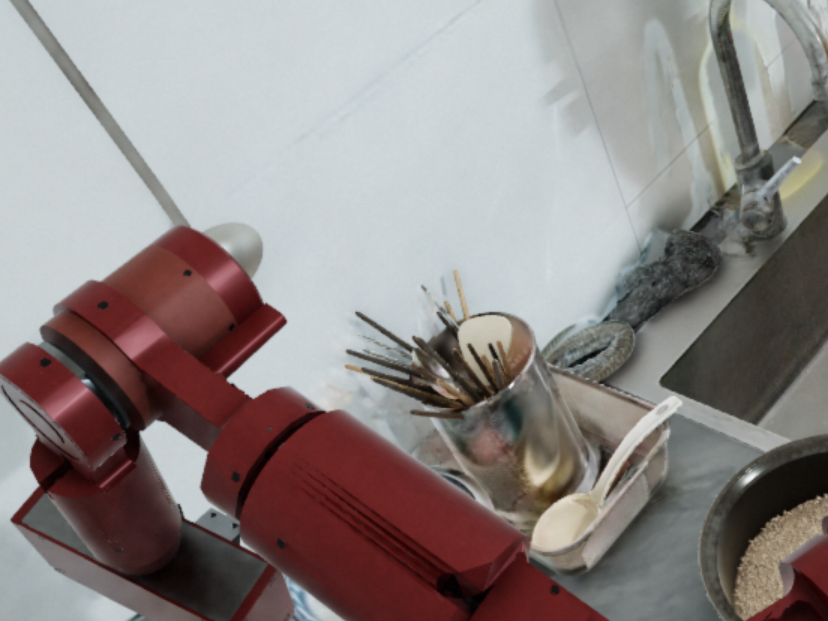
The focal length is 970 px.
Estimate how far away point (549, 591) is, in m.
0.357
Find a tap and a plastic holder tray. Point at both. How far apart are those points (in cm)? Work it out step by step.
Tap: pixel (750, 177), depth ~ 108.9 cm
Plastic holder tray: pixel (611, 525), depth ~ 88.8 cm
Gap across the image ~ 39.9 cm
Depth gap = 108.9 - 88.8 = 20.1 cm
Total distance = sqrt(gap across the image**2 + depth gap**2) = sqrt(39.9**2 + 20.1**2) = 44.7 cm
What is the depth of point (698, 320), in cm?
108.8
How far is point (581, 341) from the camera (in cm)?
109.4
